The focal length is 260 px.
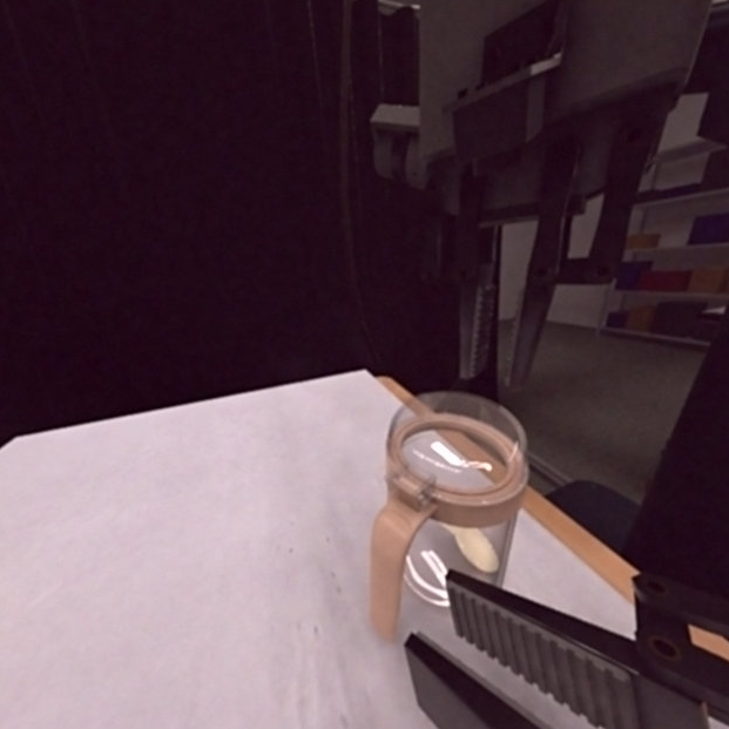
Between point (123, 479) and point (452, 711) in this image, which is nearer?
point (452, 711)

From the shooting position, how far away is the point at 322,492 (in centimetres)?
24.6

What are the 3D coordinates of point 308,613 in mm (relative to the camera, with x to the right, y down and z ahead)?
(-34, 153, 161)

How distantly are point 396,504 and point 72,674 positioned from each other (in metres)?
0.197

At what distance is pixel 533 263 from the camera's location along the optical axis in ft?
0.377

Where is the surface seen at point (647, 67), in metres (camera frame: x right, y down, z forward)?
(0.088, -0.092, 0.078)

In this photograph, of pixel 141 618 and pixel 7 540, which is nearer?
pixel 141 618

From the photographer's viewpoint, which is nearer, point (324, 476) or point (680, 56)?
point (680, 56)

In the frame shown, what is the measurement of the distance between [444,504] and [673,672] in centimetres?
7.1

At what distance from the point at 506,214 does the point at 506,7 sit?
6.9cm

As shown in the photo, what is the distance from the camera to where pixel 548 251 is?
110 mm

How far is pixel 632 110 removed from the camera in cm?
8.7

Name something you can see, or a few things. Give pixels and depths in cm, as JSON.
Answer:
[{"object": "clear jar", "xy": [446, 481], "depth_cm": 12.2}]

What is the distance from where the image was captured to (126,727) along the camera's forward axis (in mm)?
124

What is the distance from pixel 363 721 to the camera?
123 mm

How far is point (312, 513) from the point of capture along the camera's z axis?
22.5 centimetres

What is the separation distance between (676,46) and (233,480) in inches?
14.25

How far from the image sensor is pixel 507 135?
3.29 inches
